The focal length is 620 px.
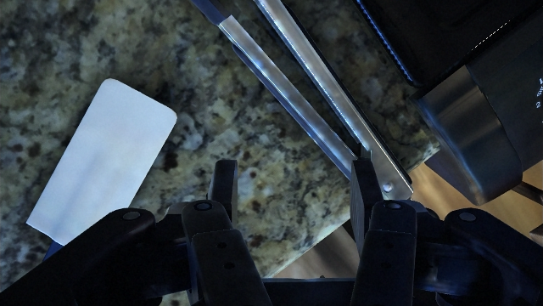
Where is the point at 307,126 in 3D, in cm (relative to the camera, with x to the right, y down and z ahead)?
(1.9, -1.4, 32.2)

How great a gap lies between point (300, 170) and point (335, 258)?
98.9cm

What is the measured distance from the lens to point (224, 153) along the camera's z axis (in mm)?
339

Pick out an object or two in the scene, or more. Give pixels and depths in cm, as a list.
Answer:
- spatula (127, 145): 32.2 cm

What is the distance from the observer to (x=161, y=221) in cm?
17.3

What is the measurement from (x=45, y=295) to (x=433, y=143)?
0.269 metres

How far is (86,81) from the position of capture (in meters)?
0.320

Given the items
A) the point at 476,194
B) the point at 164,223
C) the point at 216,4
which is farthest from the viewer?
the point at 476,194

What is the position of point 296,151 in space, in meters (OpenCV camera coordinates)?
(0.014, -0.001, 0.345)

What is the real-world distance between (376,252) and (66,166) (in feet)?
0.733

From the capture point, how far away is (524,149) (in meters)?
0.387

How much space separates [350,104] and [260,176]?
0.065 metres

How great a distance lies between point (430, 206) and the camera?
1.314 metres

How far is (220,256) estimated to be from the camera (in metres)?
0.136

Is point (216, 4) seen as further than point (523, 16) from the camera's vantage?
No

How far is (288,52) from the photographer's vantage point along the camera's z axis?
1.091 ft

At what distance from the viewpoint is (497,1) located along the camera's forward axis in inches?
12.95

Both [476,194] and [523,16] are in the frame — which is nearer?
[523,16]
